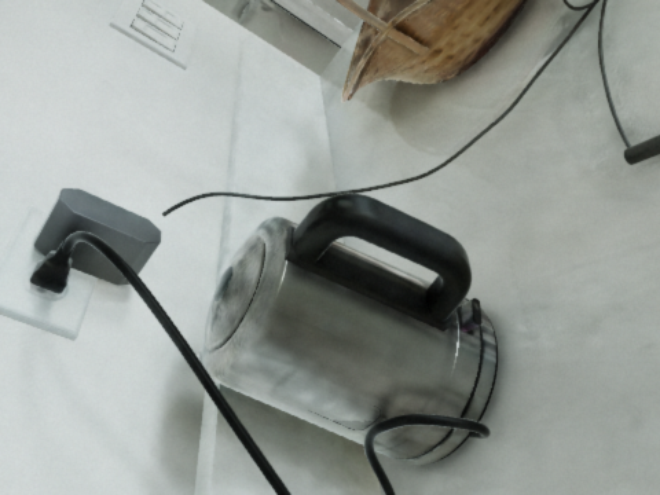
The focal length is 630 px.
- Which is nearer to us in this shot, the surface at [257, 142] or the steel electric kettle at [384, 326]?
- The steel electric kettle at [384, 326].
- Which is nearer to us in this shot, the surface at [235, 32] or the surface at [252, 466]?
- The surface at [252, 466].
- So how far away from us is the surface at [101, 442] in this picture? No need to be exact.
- Approx. 43 centimetres.
